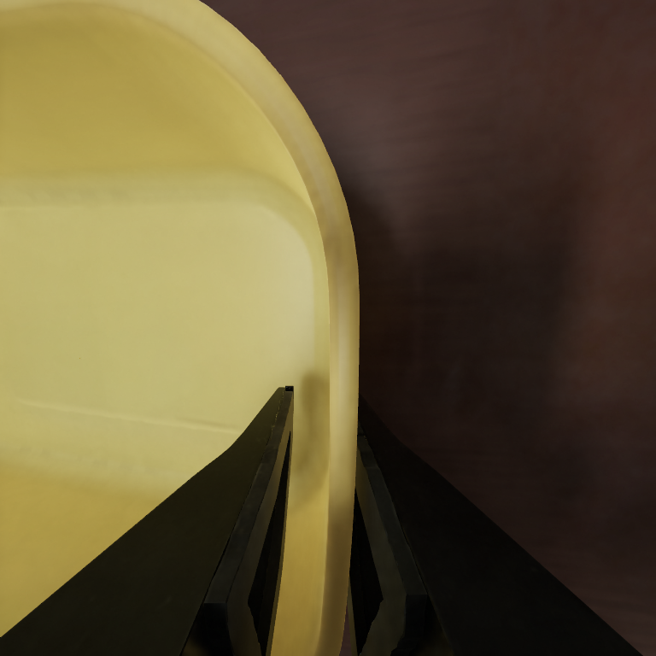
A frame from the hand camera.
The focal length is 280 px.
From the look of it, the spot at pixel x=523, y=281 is 3.8 in from the camera.
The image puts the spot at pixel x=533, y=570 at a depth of 1.4 in.
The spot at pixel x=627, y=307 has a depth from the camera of 3.6 in.
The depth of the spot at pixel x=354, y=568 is 2.7 in.
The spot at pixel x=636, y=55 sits 3.1 in from the camera.
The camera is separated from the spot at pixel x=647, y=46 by 3.1 in.
